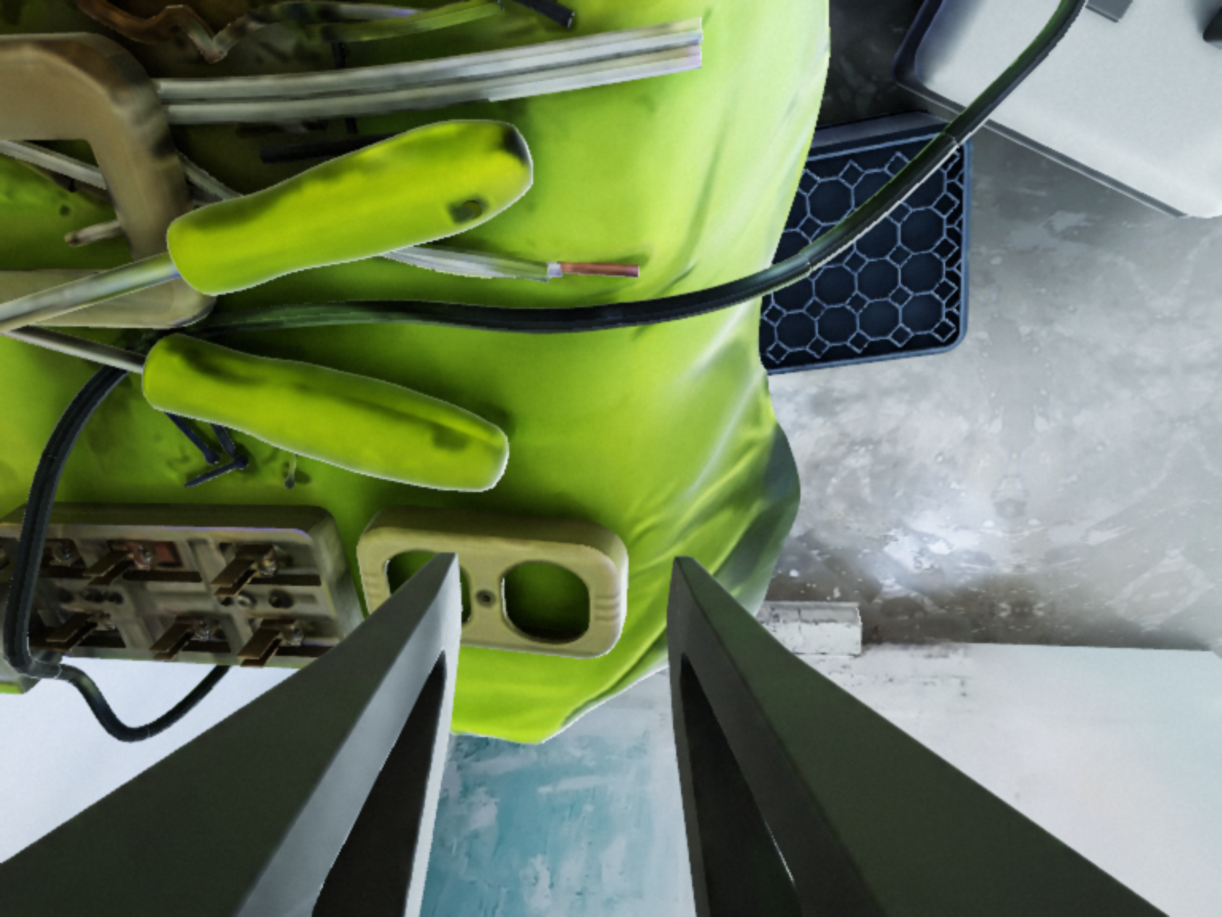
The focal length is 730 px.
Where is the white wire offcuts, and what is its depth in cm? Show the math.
Location: (303, 94)
Opposite edges: (163, 108), (699, 47)
Span in the image = √((699 − 163)² + (108 − 47)²) = 539 px
Real span ≈ 13.1 cm
Depth = focal length × real span ÷ span in the image = 730 × 13.1 ÷ 539 = 17.7 cm
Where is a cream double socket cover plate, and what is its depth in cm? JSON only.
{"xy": [503, 550], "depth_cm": 22.1}
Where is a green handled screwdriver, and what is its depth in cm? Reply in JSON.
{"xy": [355, 202], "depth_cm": 16.4}
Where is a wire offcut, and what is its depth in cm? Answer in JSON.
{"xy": [537, 274], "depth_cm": 18.7}
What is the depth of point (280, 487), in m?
0.243
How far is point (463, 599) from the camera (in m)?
0.254
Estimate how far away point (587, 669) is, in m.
0.257
